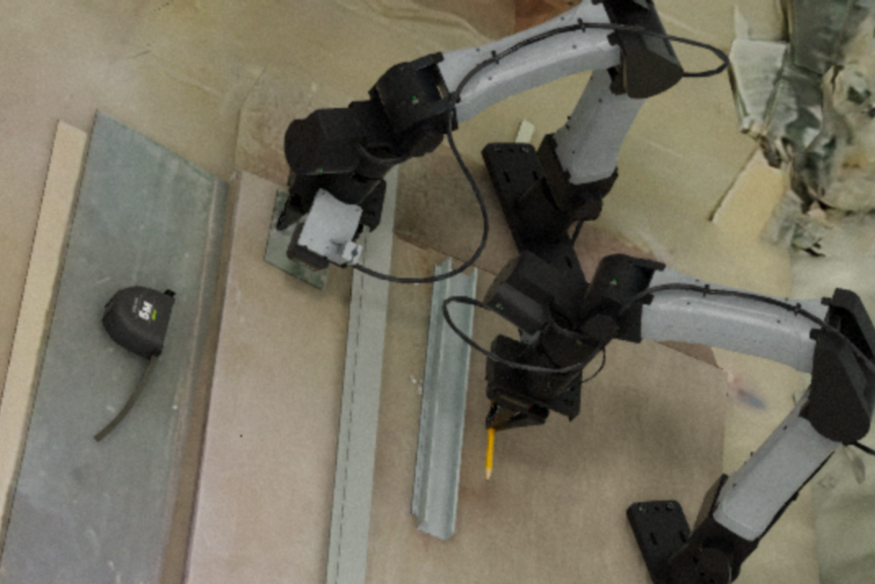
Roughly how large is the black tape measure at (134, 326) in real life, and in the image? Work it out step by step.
True size ≈ 6.8 cm
Endpoints: (129, 350), (144, 286)
Apparent size = sqrt((144 - 129)^2 + (350 - 286)^2) = 66 px
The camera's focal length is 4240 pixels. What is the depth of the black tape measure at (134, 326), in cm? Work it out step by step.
Distance = focal length * true size / apparent size = 4240 * 6.8 / 66 = 436.8 cm
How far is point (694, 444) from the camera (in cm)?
465.5
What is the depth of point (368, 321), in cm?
445.9
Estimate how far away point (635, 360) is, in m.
4.669
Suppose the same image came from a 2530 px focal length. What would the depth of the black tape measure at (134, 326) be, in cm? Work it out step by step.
Distance = focal length * true size / apparent size = 2530 * 6.8 / 66 = 260.7 cm
